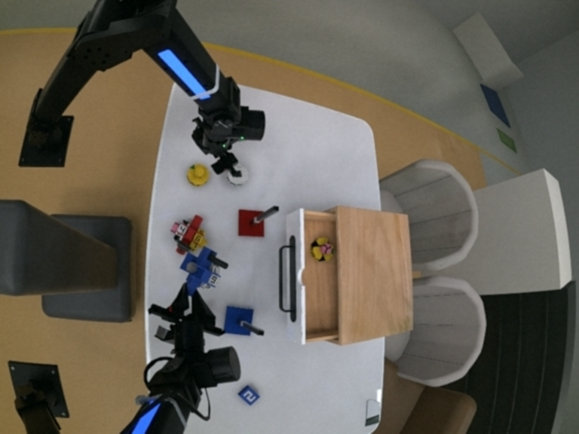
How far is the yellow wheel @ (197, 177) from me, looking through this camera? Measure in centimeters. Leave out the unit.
74.4
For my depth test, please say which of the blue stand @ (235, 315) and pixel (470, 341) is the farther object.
pixel (470, 341)
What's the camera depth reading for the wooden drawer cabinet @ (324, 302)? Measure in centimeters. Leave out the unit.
72.4
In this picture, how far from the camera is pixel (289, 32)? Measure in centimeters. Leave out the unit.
207.8
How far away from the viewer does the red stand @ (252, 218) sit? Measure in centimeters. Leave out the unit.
81.0
